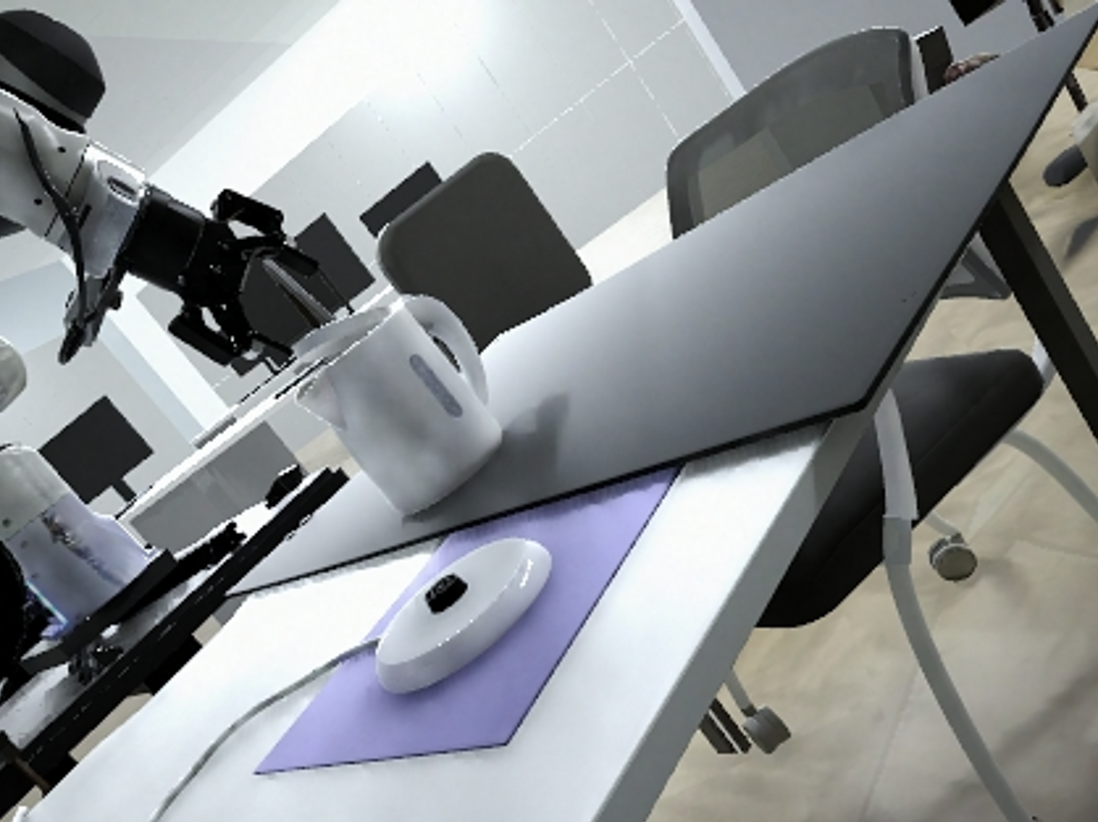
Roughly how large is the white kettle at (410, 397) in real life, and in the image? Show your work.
Actual span ~ 18.1 cm
Edge pixels: (341, 320), (477, 471)
Span in pixels = sqrt((477 - 341)**2 + (471 - 320)**2) = 203 px
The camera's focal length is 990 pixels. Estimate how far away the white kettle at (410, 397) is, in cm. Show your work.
Depth = focal length * actual span / span in pixels = 990 * 18.1 / 203 = 88.3 cm
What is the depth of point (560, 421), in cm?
85.5
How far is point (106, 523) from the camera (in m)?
1.343
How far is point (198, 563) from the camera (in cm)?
137.9
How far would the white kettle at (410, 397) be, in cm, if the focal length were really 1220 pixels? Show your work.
Depth = focal length * actual span / span in pixels = 1220 * 18.1 / 203 = 108.8 cm
